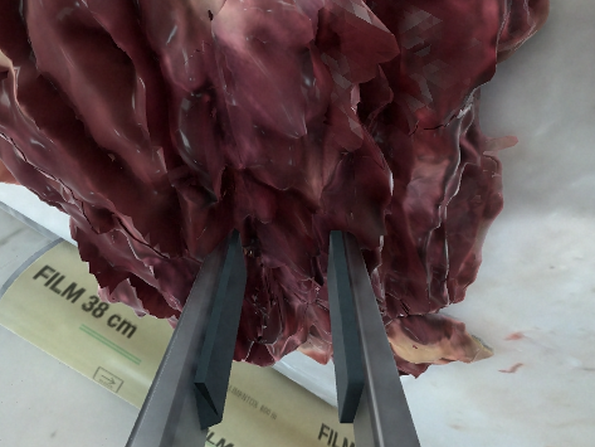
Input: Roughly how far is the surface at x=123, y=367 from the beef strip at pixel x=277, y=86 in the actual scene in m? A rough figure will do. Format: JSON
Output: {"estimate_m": 0.27}
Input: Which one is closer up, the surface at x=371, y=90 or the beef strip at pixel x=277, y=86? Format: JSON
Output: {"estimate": "beef strip at pixel x=277, y=86"}
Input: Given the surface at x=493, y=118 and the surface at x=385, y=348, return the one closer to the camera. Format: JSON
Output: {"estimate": "surface at x=385, y=348"}
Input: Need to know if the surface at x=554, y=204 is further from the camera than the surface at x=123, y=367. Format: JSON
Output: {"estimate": false}
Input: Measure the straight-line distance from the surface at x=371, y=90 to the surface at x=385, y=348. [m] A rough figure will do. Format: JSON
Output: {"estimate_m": 0.07}
